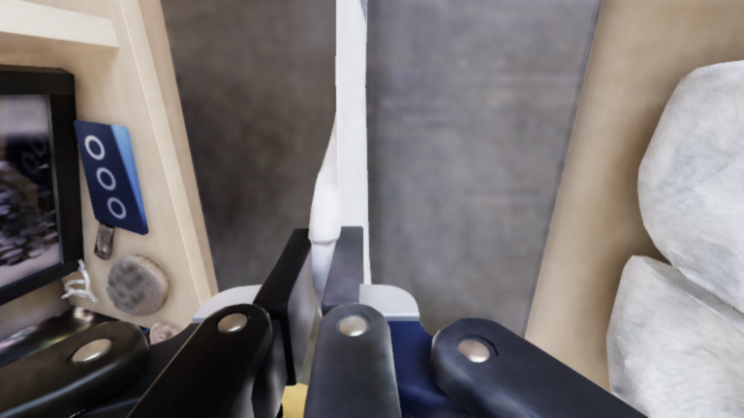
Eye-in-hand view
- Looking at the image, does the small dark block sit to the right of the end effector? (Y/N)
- N.
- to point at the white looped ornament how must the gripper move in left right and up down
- Left: 11.1 inches and down: 4.5 inches.
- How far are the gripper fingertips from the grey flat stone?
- 11.7 inches.
